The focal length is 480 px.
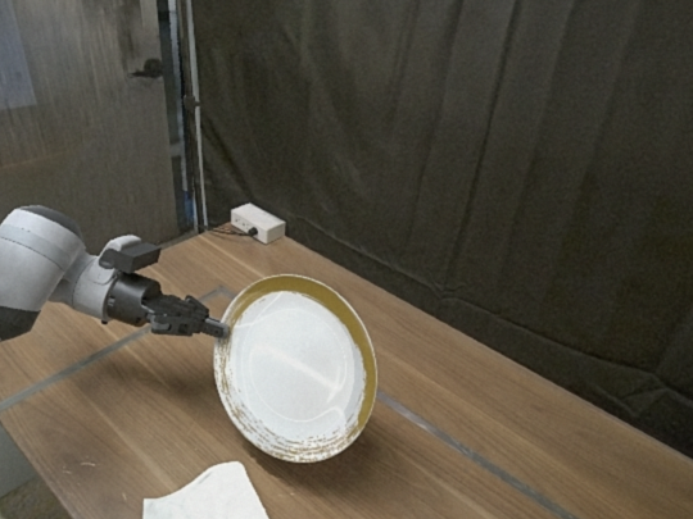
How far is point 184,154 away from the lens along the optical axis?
2473mm

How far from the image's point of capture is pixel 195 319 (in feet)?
2.25

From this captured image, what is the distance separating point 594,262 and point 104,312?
0.79m

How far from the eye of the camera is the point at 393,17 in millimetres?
856

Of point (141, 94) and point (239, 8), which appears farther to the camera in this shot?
point (141, 94)

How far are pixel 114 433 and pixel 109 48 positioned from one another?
73.19 inches

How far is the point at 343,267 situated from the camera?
47.12 inches

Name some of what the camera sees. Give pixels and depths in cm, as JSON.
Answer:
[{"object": "white plate", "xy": [266, 363], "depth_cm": 69.9}, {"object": "white box", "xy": [248, 224], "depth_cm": 124.6}, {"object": "white cloth", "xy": [194, 518], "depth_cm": 65.3}]

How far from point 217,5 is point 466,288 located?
0.85 metres

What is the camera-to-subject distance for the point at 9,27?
5.574ft

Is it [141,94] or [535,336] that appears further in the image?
[141,94]

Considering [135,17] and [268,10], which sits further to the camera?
[135,17]

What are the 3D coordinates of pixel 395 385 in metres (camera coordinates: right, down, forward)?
(0.093, 0.236, 0.901)

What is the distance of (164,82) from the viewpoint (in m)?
2.21

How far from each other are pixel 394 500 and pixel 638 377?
50.3 cm

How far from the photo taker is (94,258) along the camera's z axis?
69.6cm

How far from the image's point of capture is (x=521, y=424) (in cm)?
86.2

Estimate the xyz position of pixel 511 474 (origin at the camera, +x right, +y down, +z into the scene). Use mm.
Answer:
(264, 346, 777)
